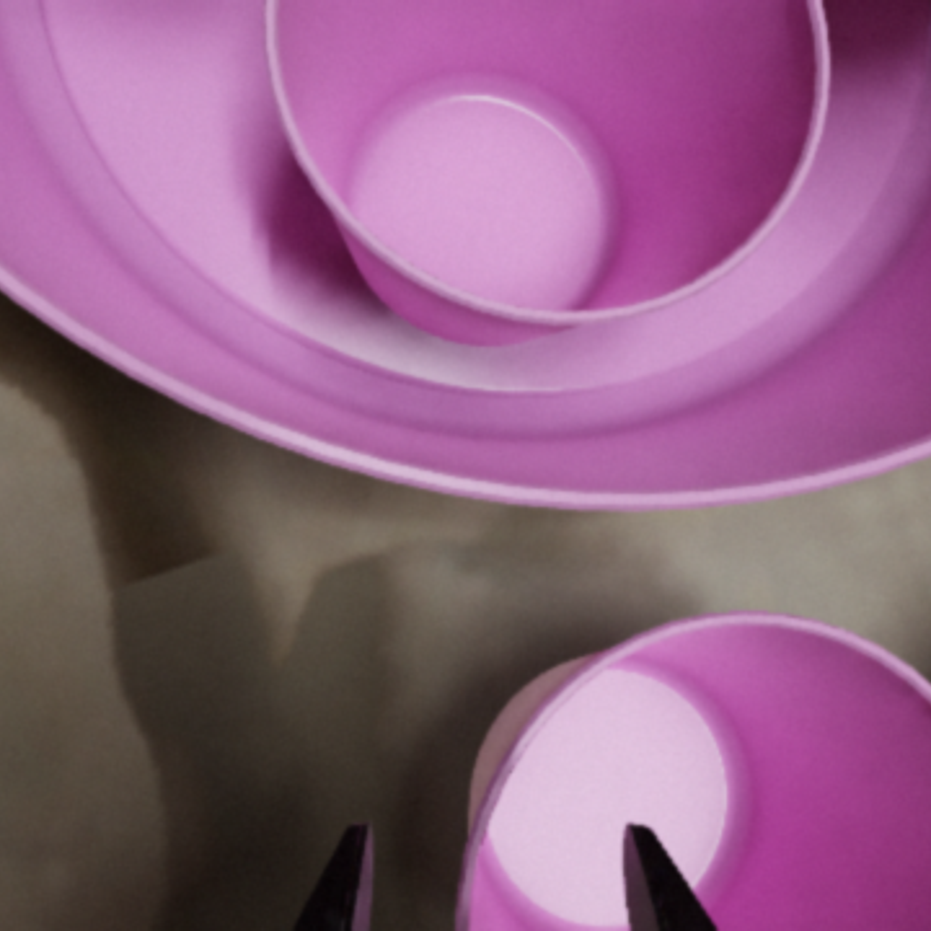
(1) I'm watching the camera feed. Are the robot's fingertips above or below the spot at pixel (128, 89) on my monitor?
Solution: Below.
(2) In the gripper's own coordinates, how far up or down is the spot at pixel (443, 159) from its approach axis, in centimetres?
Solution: Up by 4.5cm.
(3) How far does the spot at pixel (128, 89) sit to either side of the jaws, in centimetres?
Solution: Left by 7.1cm.
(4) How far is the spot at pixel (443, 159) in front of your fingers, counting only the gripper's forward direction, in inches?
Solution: 5.5in.
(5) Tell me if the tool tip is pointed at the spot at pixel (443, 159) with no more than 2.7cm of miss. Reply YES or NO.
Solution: NO.
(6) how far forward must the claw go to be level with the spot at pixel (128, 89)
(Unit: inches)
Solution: 5.5in.
